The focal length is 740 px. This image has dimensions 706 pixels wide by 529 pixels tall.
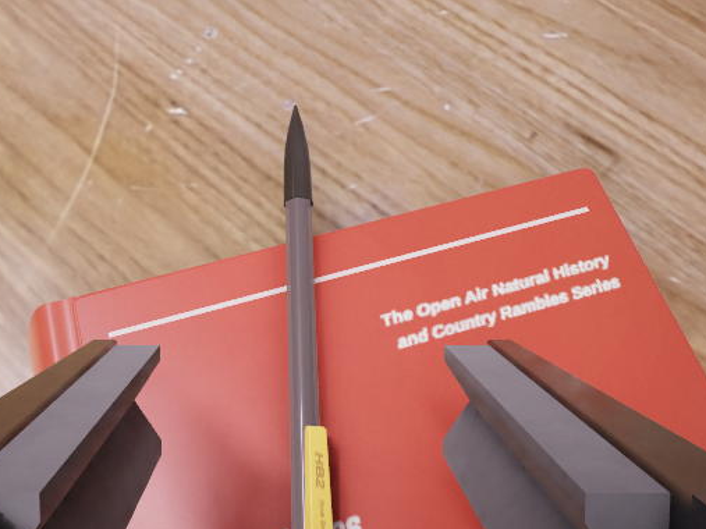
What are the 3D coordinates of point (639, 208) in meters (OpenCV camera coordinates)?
(0.095, -0.019, 0.257)

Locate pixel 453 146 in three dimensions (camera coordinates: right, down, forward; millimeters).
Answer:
(35, -41, 262)

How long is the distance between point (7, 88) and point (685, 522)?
0.262 metres

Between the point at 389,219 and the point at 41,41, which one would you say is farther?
the point at 41,41

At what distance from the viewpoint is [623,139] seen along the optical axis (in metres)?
0.268

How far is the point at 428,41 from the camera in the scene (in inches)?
11.10

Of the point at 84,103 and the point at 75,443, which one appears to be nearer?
the point at 75,443

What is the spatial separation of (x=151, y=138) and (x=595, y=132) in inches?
6.16

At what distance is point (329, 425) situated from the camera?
180 mm

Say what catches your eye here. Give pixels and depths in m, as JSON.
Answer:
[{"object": "mechanical pencil", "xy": [305, 472], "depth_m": 0.165}]

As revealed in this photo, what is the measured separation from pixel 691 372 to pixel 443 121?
0.118 metres

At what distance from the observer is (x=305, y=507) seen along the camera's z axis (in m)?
0.162

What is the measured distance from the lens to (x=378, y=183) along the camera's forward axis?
0.254m

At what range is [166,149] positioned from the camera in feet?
0.833

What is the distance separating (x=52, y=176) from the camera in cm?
24.6

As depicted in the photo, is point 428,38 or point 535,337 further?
point 428,38

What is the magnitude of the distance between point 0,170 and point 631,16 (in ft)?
0.791

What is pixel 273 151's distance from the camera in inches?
10.10
